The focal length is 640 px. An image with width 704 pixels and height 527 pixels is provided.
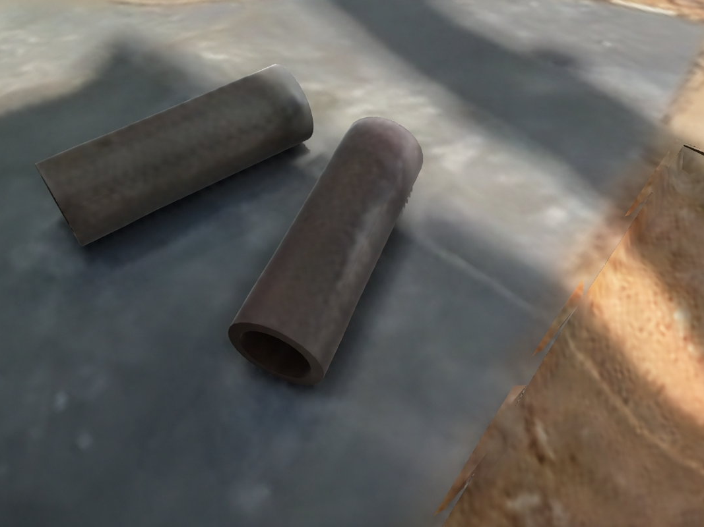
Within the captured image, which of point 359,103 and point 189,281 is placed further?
point 359,103

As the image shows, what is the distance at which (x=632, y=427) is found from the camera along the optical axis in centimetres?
18.8

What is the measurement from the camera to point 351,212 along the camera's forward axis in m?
0.17

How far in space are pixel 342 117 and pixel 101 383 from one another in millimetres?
123

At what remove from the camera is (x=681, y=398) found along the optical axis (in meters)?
0.20

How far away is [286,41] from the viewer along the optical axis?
0.841 feet

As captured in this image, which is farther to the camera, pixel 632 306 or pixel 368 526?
pixel 632 306

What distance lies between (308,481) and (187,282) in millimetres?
69

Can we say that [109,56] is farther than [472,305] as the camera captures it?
Yes

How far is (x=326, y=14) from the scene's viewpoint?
10.51 inches

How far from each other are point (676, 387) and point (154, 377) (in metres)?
0.15

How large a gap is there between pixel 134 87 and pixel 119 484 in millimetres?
151

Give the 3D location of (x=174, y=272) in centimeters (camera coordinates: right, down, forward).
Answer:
(-5.3, 0.3, 19.1)

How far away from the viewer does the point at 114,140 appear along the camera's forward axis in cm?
18.5

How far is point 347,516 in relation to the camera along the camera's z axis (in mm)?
151

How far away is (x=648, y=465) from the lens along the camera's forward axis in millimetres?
183

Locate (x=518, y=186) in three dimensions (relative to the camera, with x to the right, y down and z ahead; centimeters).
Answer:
(5.4, -2.5, 21.2)
